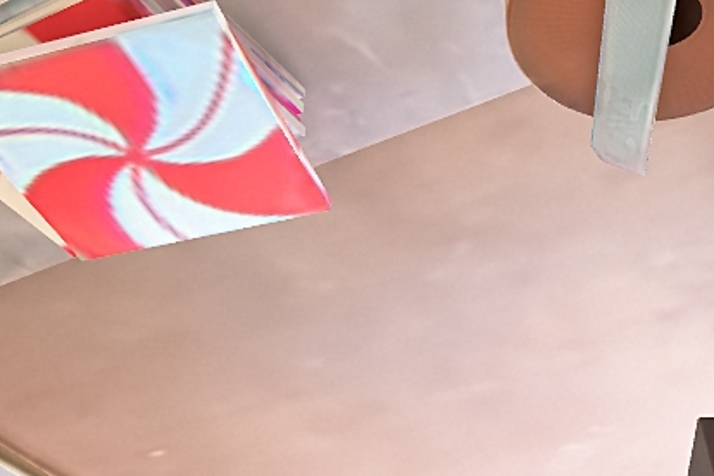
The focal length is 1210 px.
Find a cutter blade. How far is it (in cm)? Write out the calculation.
Location: (625, 137)
Endpoints: (603, 17), (672, 24)
Span in pixels = √((672 - 603)² + (24 - 17)²) = 69 px
Real span ≈ 1.8 cm
Depth = focal length × real span / span in pixels = 1210 × 1.8 / 69 = 31.6 cm
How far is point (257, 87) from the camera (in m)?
0.384
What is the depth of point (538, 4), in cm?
30.2
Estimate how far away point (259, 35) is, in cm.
42.1
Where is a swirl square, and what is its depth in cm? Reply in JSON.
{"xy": [135, 142], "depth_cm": 40.4}
